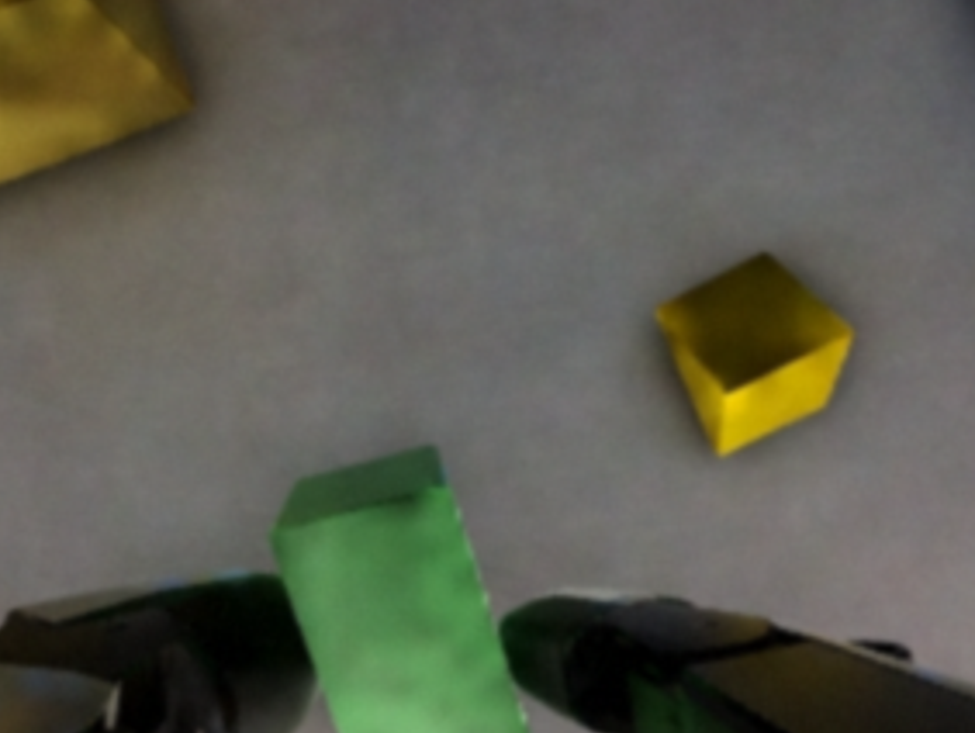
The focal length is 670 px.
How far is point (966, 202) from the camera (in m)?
0.15
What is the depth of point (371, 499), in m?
0.09
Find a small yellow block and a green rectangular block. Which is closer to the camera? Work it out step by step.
Small yellow block: at (741, 361), depth: about 14.0 cm
Green rectangular block: at (375, 658), depth: about 9.7 cm
Depths: 9.7 < 14.0
Answer: green rectangular block
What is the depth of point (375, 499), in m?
0.09
